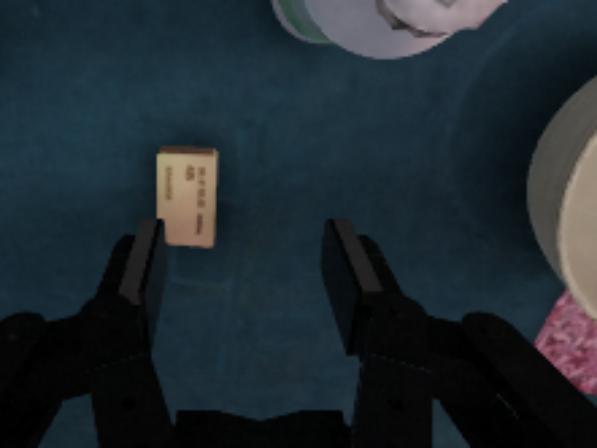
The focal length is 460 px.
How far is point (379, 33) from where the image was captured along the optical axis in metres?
0.094

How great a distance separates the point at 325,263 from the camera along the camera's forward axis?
15.4 cm

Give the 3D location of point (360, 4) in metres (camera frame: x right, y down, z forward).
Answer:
(0.011, -0.044, 0.089)

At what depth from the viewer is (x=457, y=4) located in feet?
0.268

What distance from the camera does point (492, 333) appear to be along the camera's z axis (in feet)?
0.362

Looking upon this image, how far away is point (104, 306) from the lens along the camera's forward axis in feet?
0.336

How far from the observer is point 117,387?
82mm

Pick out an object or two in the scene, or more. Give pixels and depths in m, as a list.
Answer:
- cream eraser block [174,187]: 0.187 m

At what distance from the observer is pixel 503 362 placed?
0.347 feet

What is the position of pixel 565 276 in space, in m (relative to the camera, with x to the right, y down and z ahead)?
(0.087, 0.016, 0.178)

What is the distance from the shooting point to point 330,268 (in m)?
0.147

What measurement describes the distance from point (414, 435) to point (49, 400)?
0.256 feet
